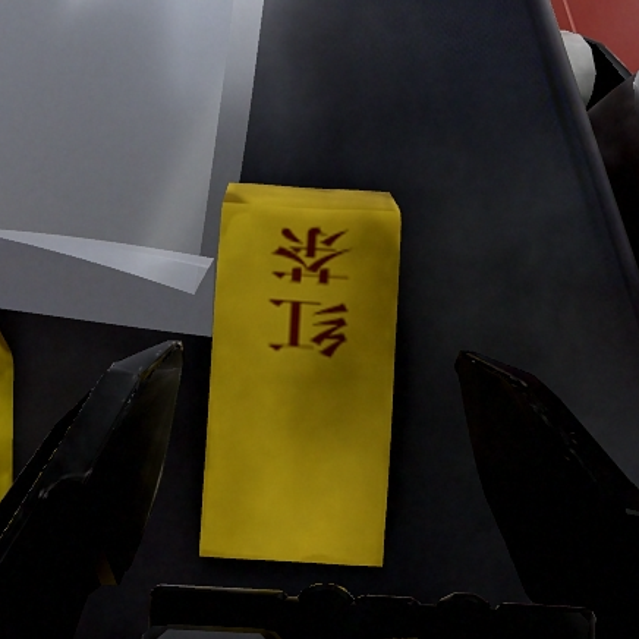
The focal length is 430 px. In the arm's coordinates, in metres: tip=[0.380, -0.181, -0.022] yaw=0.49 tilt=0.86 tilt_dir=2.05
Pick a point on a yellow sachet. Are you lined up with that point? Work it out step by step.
Yellow sachet: pixel (311, 402)
Going straight down, the gripper lands at: (309, 376)
Offset right in the image ≈ 0.002 m
Offset up in the image ≈ -0.008 m
Image right, in the arm's axes = (cos(yaw), sin(yaw)) = (cos(0.49), sin(0.49)) = (0.882, 0.471)
Image up, in the arm's axes = (-sin(yaw), cos(yaw)) = (-0.471, 0.882)
Move = offset right × image right + offset up × image up = 0.002 × (0.882, 0.471) + (-0.008) × (-0.471, 0.882) = (0.006, -0.006) m
New position = tip + move = (0.380, -0.181) + (0.006, -0.006) = (0.386, -0.187) m
Length of the move = √(0.006² + (-0.006)²) = 0.008 m
Lined up (within 0.02 m)? 0.008 < 0.02, so yes
